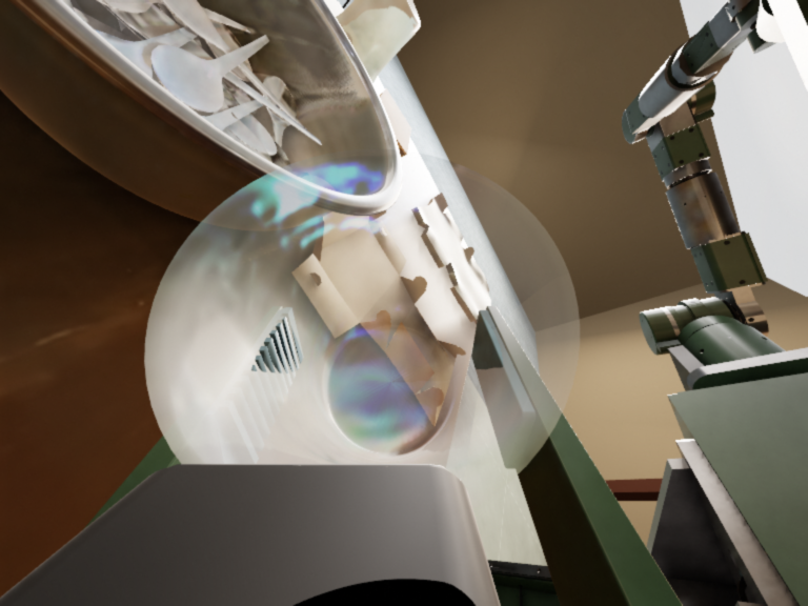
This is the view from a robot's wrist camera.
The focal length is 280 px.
### What about the white plastic spoon located at (204, 95), within 0.4 m of the jaw tips?
yes

